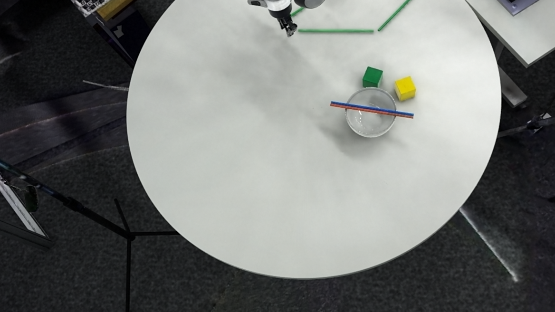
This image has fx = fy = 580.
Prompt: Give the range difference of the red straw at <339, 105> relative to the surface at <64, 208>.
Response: -93 centimetres.

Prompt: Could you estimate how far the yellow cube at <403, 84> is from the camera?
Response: 176 centimetres.

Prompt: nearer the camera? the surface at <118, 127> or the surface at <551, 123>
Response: The surface at <551, 123>.

